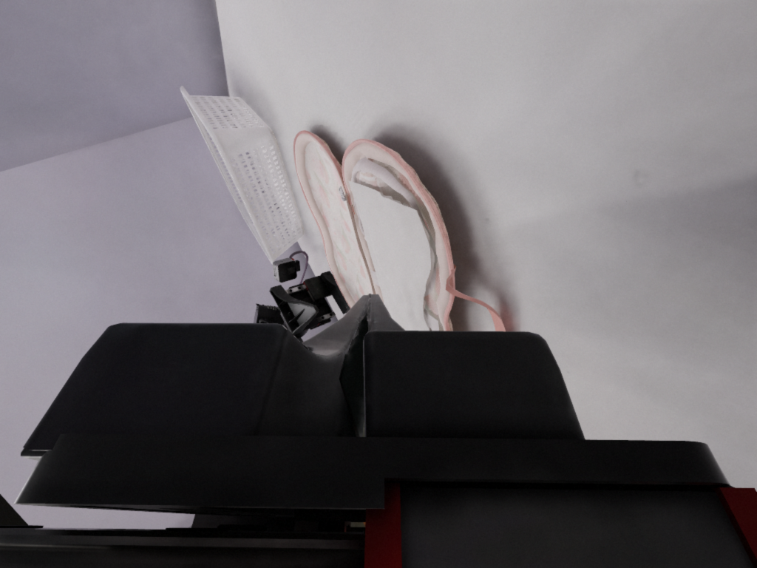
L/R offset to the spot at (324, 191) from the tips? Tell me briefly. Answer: Approximately 7.9 cm to the left.
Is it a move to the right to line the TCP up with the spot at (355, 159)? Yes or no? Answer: no
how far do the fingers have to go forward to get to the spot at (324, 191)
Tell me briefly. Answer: Still 31.0 cm.
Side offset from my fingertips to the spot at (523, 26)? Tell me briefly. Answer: Approximately 6.8 cm to the right.
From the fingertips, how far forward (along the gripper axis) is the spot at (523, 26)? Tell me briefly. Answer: Estimated 9.1 cm.
